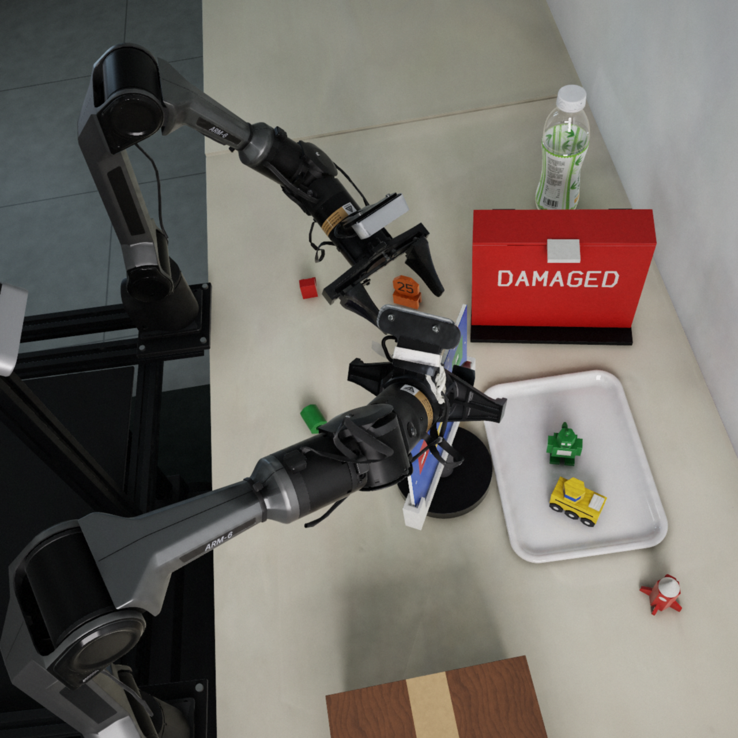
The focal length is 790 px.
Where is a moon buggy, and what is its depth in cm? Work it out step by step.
Pixel: (562, 494)
Edge pixels: (554, 489), (601, 511)
Size in pixels = √((601 − 554)² + (511 − 489)²) = 52 px
True size ≈ 6.2 cm
Distance from the camera = focal length × true size / size in pixels = 790 × 6.2 / 52 = 94.2 cm
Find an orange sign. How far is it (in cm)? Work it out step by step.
Pixel: (405, 285)
Edge pixels: (394, 288), (421, 295)
Size in pixels = √((421 − 394)² + (295 − 288)²) = 28 px
True size ≈ 4.2 cm
Distance from the camera = focal length × true size / size in pixels = 790 × 4.2 / 28 = 118.5 cm
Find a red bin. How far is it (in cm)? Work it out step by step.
Pixel: (560, 285)
Edge pixels: (472, 274), (646, 277)
Size in pixels = √((646 − 472)² + (277 − 274)²) = 174 px
True size ≈ 23.0 cm
Distance from the camera = focal length × true size / size in pixels = 790 × 23.0 / 174 = 104.4 cm
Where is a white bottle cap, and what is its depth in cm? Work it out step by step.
Pixel: (578, 95)
Edge pixels: (557, 95), (585, 99)
Size in pixels = √((585 − 557)² + (99 − 95)²) = 28 px
True size ≈ 3.9 cm
Distance from the camera = focal length × true size / size in pixels = 790 × 3.9 / 28 = 110.0 cm
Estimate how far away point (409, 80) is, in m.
1.49
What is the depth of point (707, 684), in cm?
89.3
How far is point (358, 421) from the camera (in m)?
0.64
